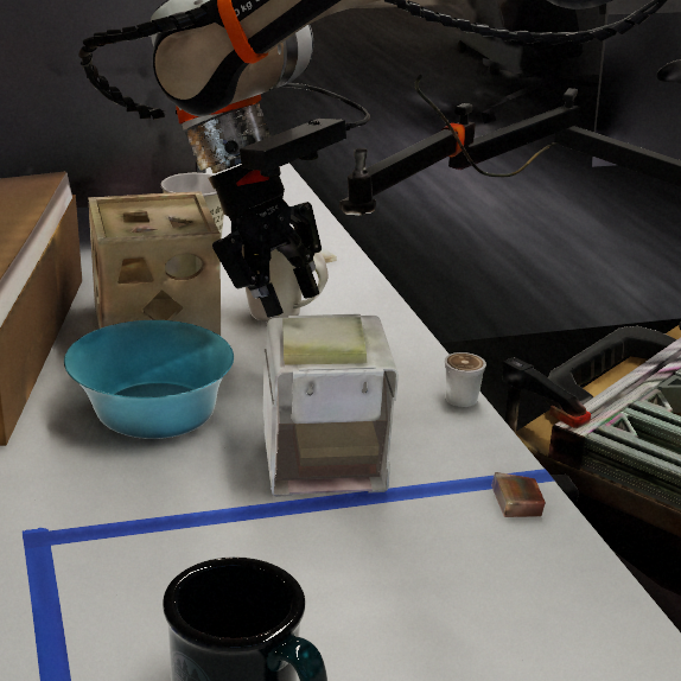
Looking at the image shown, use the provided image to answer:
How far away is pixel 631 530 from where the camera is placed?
1.291 meters

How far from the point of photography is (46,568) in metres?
1.040

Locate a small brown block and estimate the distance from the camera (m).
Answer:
(532, 504), 1.141 m

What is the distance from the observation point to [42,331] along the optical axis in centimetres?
137.2

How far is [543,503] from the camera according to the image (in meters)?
1.142

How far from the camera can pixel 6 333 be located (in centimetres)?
121.7

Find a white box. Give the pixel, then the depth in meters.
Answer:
(332, 403), 1.114 meters

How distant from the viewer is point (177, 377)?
4.429 feet

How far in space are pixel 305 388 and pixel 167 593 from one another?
0.939 feet

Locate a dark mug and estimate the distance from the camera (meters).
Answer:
(239, 679), 0.843 meters

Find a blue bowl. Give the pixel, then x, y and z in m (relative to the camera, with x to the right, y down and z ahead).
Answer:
[148, 399], at (-0.191, 0.058, 1.190)

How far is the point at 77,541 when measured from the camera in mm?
1078

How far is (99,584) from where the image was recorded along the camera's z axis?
3.361 feet

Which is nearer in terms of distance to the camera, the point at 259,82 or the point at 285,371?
the point at 285,371

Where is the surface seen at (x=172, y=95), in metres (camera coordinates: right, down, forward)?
(-0.166, -0.242, 1.197)

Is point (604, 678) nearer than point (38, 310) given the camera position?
Yes

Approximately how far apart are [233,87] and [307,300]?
0.370m

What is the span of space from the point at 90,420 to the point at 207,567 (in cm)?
41.5

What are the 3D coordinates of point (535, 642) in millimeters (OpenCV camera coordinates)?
(160, 248, 984)

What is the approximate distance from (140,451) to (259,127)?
1.235ft

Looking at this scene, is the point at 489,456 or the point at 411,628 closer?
the point at 411,628
